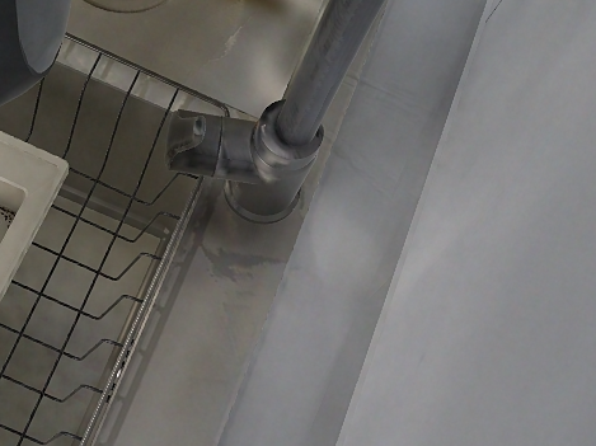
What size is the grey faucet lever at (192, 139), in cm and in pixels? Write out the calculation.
True size ≈ 3.6 cm
Edges: (187, 172), (197, 111)
Size in the image = √((197 − 187)² + (172 − 111)²) = 62 px
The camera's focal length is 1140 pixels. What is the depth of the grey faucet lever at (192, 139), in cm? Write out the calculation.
Distance = focal length × true size ÷ size in the image = 1140 × 3.6 ÷ 62 = 66.2 cm
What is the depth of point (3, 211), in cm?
72.7
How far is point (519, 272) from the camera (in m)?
0.48
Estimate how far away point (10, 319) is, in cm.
84.5
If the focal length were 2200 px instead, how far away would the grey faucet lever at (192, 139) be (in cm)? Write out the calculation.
Distance = focal length × true size ÷ size in the image = 2200 × 3.6 ÷ 62 = 127.7 cm
